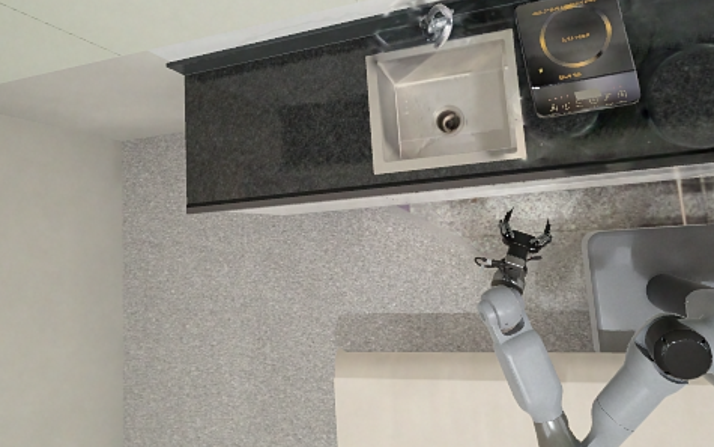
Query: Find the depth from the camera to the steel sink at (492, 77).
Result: Approximately 1.57 m.
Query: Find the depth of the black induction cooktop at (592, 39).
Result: Approximately 1.20 m.
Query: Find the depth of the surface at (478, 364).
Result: Approximately 1.59 m.
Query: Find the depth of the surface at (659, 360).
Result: Approximately 0.91 m.
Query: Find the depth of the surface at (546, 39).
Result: Approximately 1.24 m.
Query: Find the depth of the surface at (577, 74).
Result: Approximately 1.21 m.
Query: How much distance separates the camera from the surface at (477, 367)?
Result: Approximately 1.58 m.
